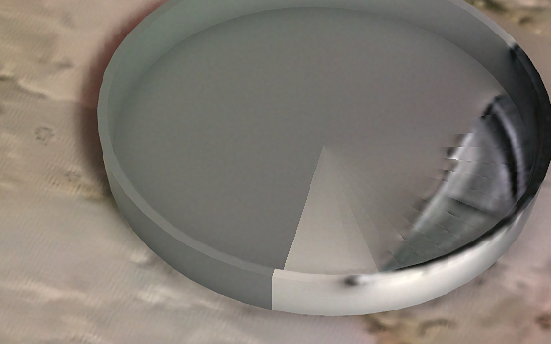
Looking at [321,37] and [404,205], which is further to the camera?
[321,37]

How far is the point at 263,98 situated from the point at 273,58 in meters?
0.023

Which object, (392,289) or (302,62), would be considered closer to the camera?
(392,289)

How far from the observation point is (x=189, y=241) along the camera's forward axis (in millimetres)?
920

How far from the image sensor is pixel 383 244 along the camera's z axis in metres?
0.947

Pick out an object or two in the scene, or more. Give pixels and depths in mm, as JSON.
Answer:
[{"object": "round grey tray", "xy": [358, 129], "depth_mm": 989}]

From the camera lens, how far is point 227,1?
1026mm

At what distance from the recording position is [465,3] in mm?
1017

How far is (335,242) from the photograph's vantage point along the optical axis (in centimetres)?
94.7

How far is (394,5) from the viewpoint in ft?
3.386

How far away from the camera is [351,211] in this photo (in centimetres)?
95.8

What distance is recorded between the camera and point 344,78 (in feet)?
3.312

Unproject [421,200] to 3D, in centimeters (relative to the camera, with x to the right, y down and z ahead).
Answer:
(5.6, 1.1, 96.4)

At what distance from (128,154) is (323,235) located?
0.280 feet

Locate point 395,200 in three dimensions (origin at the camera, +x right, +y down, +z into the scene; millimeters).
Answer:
(46, 11, 963)

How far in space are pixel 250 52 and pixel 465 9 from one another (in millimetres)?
88
